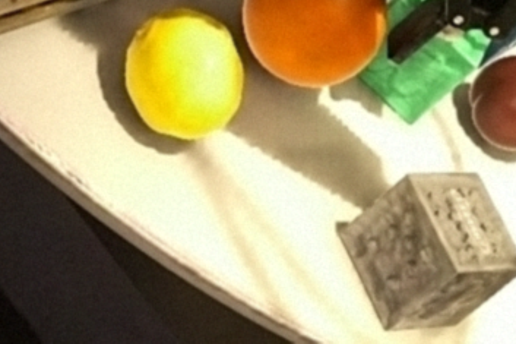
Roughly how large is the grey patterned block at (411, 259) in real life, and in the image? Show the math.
Actual span ≈ 7.5 cm
Opposite edges: (363, 285), (499, 214)
Span in the image = sqrt((499 - 363)^2 + (285 - 214)^2) = 153 px
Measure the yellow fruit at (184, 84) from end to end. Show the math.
Actual span ≈ 5.9 cm
Opposite edges: (184, 9), (184, 138)
Span in the image = 138 - 9 = 129 px
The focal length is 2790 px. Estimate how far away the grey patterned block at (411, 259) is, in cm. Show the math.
Distance = focal length * actual span / span in the image = 2790 * 7.5 / 153 = 136.8 cm
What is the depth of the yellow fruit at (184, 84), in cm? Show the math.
Distance = focal length * actual span / span in the image = 2790 * 5.9 / 129 = 127.6 cm
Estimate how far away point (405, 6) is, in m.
1.416
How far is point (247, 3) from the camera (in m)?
1.370
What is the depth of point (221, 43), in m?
1.278
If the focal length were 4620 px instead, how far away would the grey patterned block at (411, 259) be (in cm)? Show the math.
Distance = focal length * actual span / span in the image = 4620 * 7.5 / 153 = 226.5 cm
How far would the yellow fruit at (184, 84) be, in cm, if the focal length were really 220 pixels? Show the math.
Distance = focal length * actual span / span in the image = 220 * 5.9 / 129 = 10.1 cm
